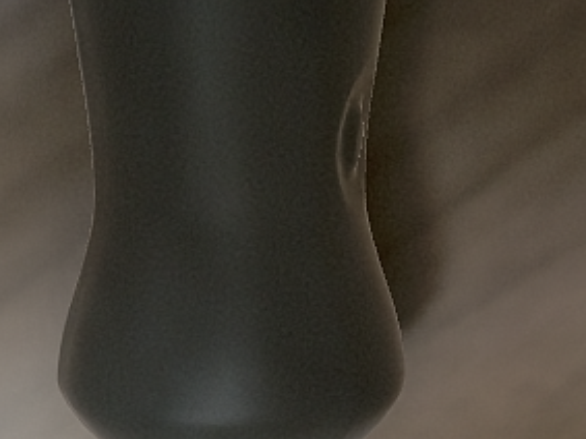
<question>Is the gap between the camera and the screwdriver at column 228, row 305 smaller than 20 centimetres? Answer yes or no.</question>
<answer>yes</answer>
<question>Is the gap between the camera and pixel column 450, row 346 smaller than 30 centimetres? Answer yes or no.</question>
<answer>yes</answer>
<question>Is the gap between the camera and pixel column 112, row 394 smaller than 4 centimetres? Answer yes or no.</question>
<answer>no</answer>
